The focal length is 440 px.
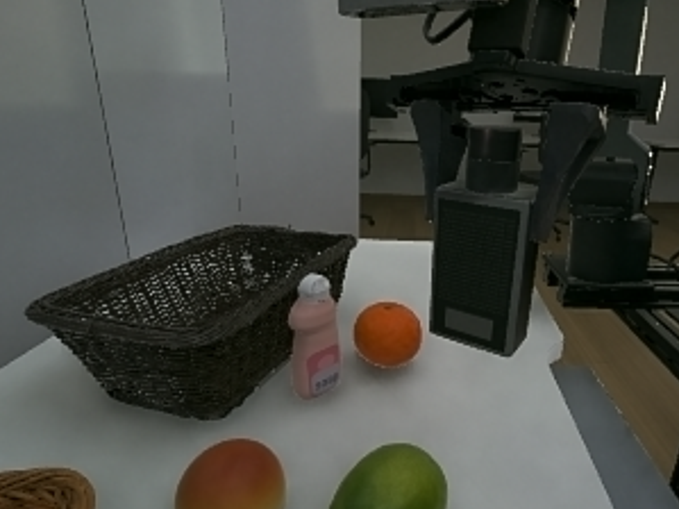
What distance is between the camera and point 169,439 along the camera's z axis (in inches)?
15.50

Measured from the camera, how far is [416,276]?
716 millimetres

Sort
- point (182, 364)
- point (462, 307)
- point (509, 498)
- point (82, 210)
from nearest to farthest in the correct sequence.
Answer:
point (462, 307) → point (509, 498) → point (182, 364) → point (82, 210)

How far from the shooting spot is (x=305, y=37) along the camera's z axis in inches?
44.88

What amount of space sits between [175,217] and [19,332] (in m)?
0.330

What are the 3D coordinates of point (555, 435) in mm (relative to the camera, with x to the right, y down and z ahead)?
(190, 158, 352)

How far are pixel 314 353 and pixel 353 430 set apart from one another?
0.076 meters

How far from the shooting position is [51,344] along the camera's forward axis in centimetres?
56.5

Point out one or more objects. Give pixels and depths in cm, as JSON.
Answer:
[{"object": "dark brown wicker basket", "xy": [244, 337], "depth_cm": 39.5}, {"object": "pink bottle", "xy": [307, 371], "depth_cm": 41.1}, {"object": "orange fruit", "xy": [396, 337], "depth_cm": 43.8}, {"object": "dark pump bottle", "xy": [468, 210], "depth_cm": 25.4}]

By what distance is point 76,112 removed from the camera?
0.615 metres

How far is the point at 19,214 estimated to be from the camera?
1.802 feet

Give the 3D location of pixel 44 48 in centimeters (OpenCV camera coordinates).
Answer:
(-31.4, -22.5, 57.1)

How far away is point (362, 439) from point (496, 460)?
0.366 feet

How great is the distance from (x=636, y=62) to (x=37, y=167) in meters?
0.677

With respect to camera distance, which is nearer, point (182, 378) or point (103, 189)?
point (182, 378)

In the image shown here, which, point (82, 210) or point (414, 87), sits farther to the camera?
point (82, 210)

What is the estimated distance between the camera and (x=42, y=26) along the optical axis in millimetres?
567

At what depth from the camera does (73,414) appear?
1.434 feet
